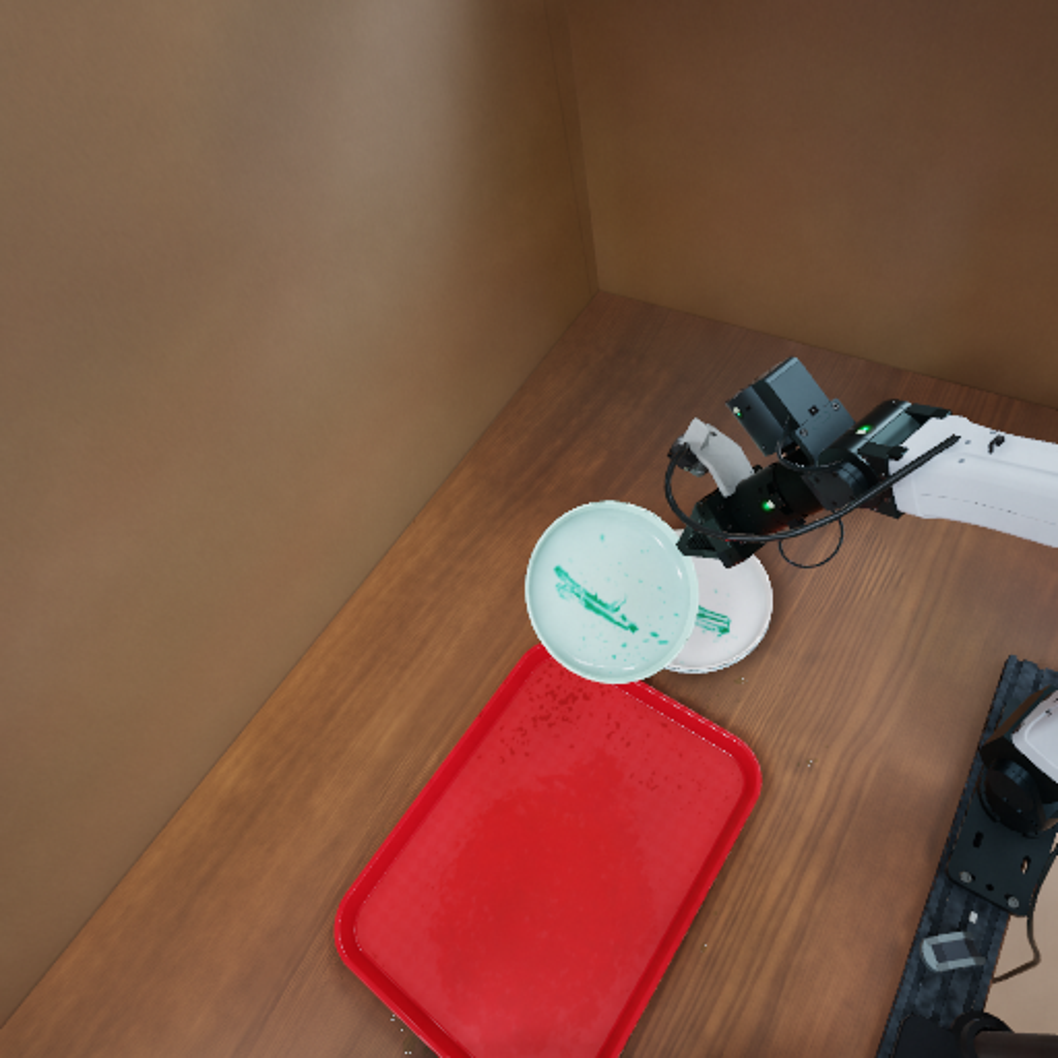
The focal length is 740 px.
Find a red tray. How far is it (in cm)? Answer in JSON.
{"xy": [569, 945], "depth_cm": 72.5}
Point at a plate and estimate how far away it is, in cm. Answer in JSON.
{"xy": [633, 569], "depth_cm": 78.2}
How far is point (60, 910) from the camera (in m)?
0.79
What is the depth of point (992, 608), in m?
0.84
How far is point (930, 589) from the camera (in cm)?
87.1
